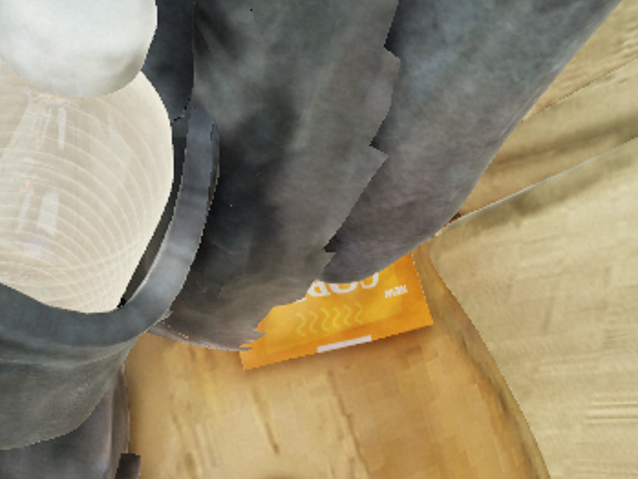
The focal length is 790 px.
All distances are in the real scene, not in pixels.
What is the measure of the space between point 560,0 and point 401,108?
0.173 ft

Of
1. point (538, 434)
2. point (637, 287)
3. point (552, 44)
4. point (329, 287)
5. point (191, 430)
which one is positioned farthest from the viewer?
point (538, 434)

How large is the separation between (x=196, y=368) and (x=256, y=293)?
0.210 metres

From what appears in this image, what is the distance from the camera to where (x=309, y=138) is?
0.203 metres

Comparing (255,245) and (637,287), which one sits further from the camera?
(637,287)

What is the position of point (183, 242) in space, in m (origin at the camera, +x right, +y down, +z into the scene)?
(-0.036, 0.001, 0.214)

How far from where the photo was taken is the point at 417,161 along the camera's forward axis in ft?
0.685

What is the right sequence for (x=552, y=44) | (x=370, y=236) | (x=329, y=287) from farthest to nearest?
(x=329, y=287) > (x=370, y=236) > (x=552, y=44)

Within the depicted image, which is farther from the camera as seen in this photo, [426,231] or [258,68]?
[426,231]

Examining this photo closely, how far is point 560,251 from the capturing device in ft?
1.454

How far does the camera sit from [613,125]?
40.5 cm

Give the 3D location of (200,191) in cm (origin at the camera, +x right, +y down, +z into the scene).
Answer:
(-3.2, -1.3, 21.4)

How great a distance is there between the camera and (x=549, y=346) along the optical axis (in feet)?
1.587

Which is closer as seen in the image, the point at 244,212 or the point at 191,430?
the point at 244,212

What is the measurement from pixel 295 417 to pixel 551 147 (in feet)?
0.730

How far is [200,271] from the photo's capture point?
0.805ft

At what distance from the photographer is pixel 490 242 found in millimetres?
484

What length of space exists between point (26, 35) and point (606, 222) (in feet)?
1.103

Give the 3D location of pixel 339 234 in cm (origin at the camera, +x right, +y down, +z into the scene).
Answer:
(0.7, -0.1, 25.7)

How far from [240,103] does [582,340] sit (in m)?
0.326

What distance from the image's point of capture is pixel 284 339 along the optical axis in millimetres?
474

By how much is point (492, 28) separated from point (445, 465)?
0.408 m

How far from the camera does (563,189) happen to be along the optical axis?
429 mm
